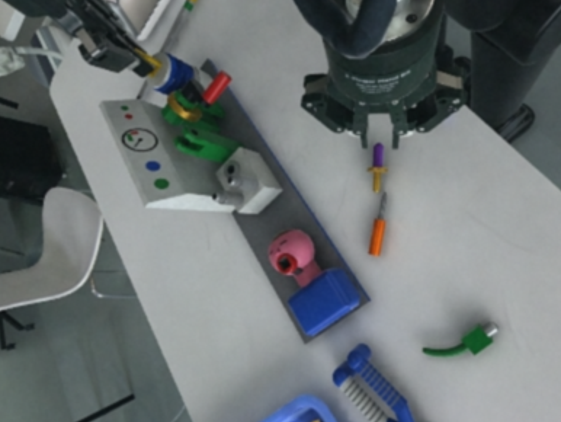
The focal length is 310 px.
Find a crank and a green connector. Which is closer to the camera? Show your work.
Crank: at (192, 95), depth: about 41.6 cm
Green connector: at (478, 333), depth: about 30.9 cm
Depths: 30.9 < 41.6
Closer to the camera: green connector
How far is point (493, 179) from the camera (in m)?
0.324
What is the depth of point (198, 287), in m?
0.514
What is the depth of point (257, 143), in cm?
45.7
